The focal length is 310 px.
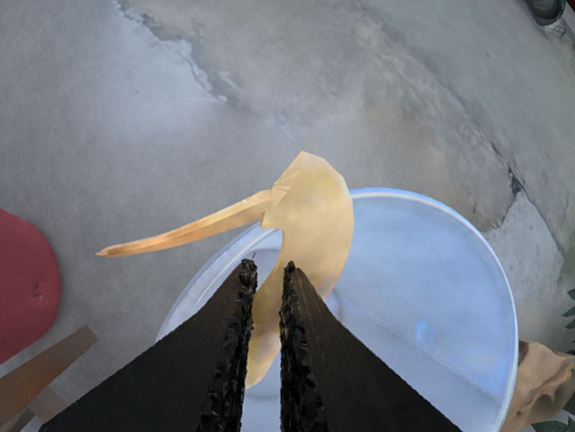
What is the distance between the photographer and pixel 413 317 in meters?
0.354

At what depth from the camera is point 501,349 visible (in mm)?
229

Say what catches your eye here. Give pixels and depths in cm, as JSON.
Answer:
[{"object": "bent yellow-orange strip", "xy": [307, 198], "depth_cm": 7.8}]

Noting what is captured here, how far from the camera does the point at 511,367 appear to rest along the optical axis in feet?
0.705

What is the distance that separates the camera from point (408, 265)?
12.52 inches

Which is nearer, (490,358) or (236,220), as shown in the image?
(236,220)

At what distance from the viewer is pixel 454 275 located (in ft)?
0.875

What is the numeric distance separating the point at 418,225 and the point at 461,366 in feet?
0.586

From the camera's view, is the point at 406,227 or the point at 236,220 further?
the point at 406,227

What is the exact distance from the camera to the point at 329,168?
3.15 inches

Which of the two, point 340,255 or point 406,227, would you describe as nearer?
point 340,255

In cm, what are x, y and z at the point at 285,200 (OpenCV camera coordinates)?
(0.0, -0.4, 7.7)

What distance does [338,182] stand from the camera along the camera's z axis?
82mm

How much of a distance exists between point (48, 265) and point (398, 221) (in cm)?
47.9

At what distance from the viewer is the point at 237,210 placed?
3.11 inches

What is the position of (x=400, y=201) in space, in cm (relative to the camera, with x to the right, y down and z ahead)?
(7.7, -0.9, 20.1)

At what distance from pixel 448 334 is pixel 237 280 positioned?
31.6 centimetres

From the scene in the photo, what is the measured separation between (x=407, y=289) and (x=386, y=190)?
20.4 centimetres
